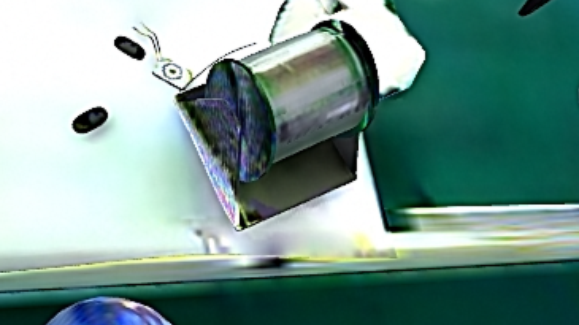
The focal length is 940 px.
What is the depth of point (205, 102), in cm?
52.8
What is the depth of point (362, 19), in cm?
64.9
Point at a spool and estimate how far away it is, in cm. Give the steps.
Location: (249, 140)
Edges: (200, 156), (378, 78)
Apparent size = sqrt((378 - 200)^2 + (156 - 78)^2) = 194 px
Real size ≈ 11.3 cm
Distance = focal length * real size / apparent size = 940 * 11.3 / 194 = 54.8 cm
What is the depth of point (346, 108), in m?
0.524
